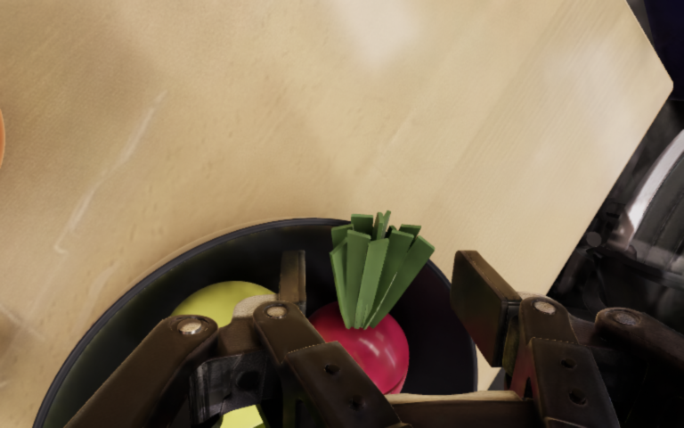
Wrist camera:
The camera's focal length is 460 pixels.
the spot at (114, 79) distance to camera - 18 centimetres.
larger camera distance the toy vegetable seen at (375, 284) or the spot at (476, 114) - The spot at (476, 114).
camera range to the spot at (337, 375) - 8 centimetres.
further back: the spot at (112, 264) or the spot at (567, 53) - The spot at (567, 53).
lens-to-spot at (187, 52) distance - 19 centimetres.
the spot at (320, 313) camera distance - 20 centimetres.
